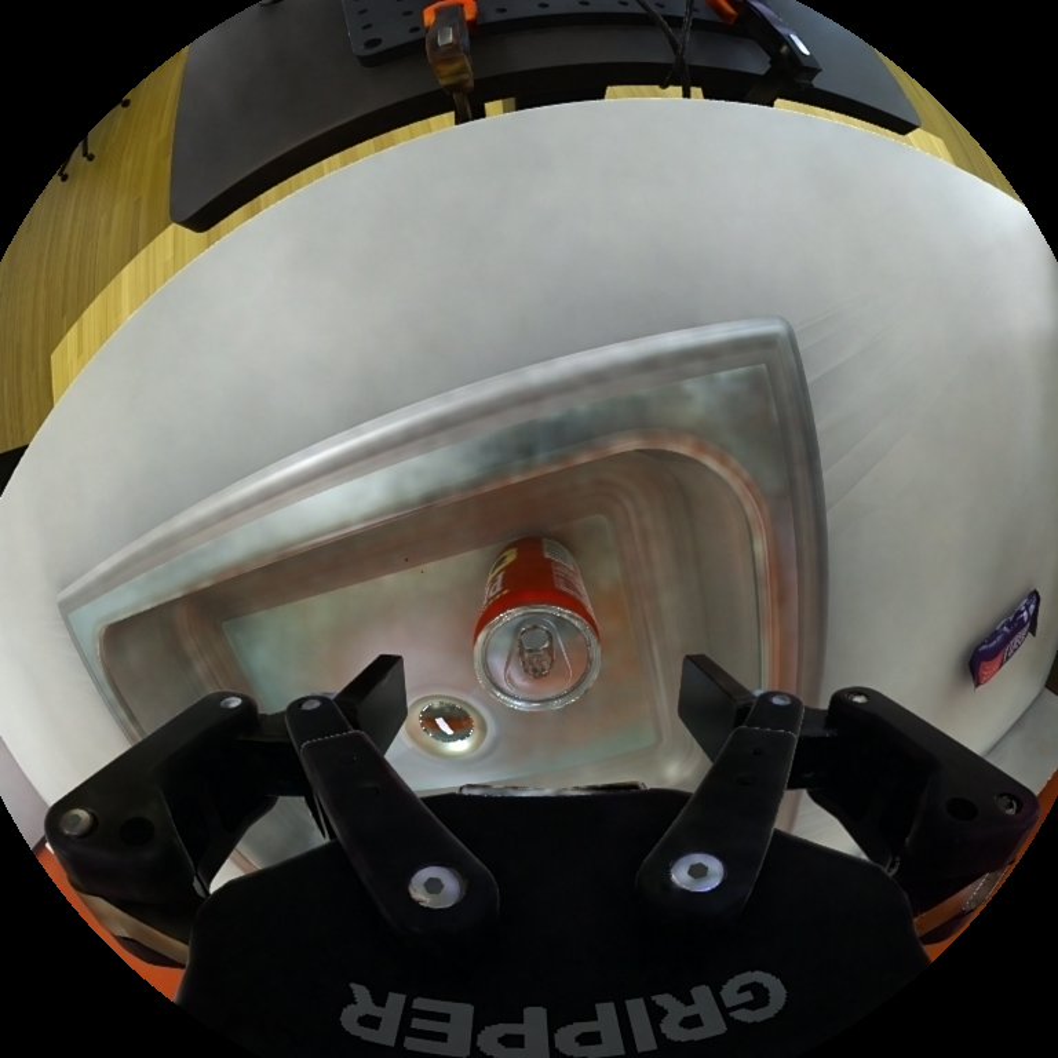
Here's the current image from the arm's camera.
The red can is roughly 0.051 m across.
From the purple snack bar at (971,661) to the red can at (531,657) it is 0.316 m.
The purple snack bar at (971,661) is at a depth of 0.154 m.
